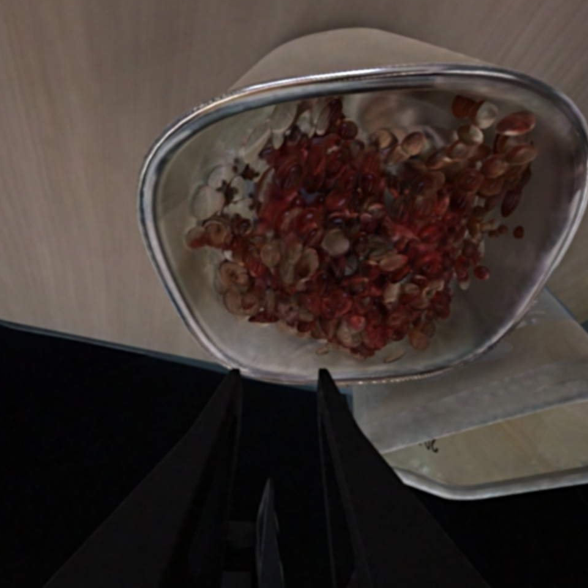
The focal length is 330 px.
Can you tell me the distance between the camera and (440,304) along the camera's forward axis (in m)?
0.161

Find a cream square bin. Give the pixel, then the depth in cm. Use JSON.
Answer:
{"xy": [540, 369], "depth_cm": 16.3}

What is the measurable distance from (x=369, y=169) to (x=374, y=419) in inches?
6.55

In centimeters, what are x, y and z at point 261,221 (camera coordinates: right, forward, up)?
(-1.3, 12.8, 2.8)

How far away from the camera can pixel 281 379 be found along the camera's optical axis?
0.181 m

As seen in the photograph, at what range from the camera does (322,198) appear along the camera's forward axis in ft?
0.365

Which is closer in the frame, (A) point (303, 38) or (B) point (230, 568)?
(A) point (303, 38)

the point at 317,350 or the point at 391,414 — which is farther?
the point at 391,414

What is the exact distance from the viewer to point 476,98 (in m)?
0.097

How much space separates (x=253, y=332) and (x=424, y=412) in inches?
4.33

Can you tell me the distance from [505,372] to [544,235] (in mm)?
88

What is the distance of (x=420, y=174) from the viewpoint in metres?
0.113

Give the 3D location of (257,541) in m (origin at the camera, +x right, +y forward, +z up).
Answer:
(-0.033, 0.301, -0.225)

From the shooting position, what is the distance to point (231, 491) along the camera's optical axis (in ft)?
0.357

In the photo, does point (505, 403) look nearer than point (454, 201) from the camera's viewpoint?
No

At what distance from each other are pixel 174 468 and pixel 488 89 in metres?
0.117

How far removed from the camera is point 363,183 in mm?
109

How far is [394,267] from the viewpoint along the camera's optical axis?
0.351ft
